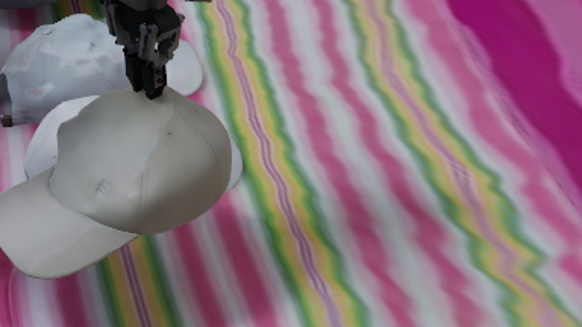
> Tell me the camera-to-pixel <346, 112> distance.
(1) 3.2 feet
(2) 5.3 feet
2
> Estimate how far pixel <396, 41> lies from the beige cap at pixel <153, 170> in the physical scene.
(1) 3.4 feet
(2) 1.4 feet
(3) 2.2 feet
3
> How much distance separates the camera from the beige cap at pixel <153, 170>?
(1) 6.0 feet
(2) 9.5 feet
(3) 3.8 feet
3
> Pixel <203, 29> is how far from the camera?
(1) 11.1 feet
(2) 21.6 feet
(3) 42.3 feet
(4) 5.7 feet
4
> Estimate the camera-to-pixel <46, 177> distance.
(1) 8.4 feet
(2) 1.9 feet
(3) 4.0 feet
3
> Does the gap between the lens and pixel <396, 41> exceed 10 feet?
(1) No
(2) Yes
1
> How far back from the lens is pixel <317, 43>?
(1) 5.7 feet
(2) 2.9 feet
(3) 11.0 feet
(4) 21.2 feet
1
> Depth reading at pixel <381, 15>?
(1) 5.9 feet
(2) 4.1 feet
1
